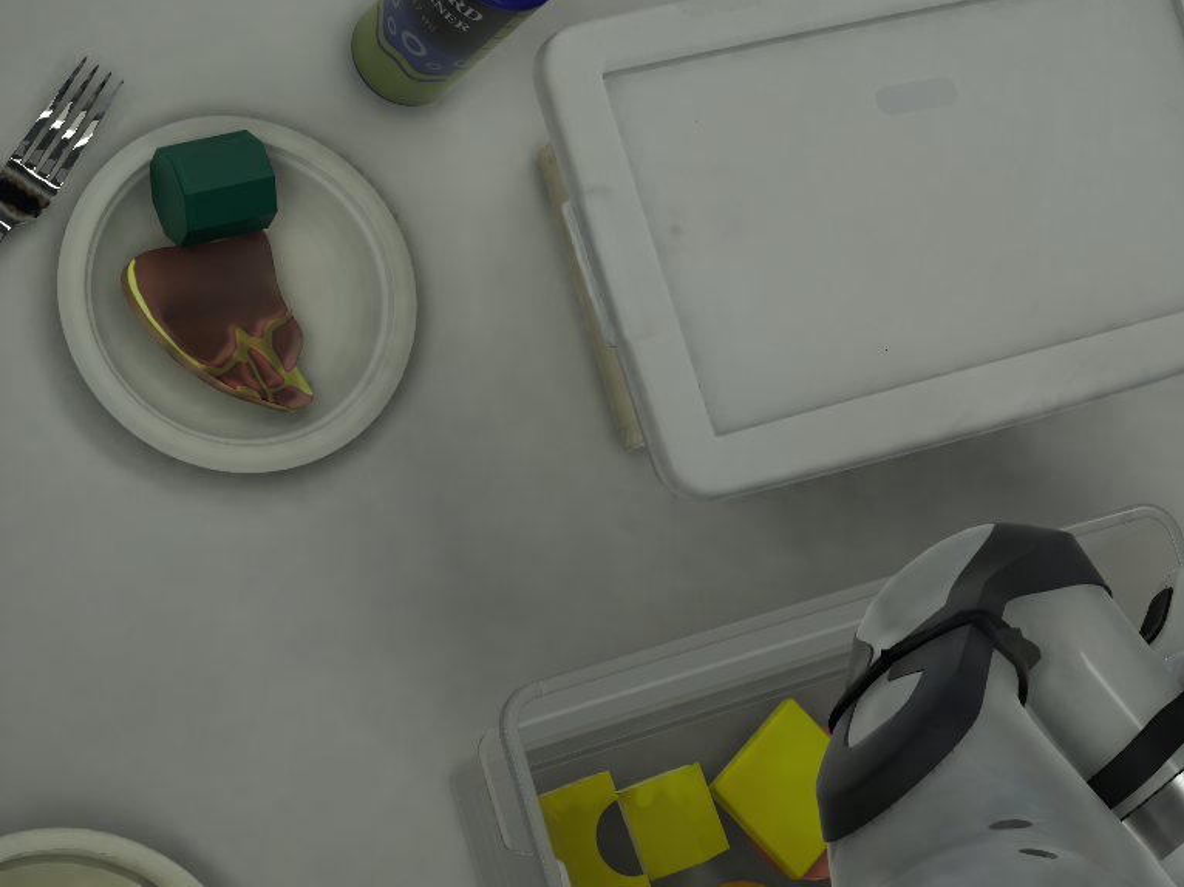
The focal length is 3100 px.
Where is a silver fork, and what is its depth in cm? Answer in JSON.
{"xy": [20, 200], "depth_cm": 127.2}
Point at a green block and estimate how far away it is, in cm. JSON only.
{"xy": [192, 195], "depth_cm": 126.4}
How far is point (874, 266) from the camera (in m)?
1.28
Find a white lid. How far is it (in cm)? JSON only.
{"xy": [895, 305], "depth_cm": 127.9}
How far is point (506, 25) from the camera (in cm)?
126.5
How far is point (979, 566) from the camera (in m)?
1.06
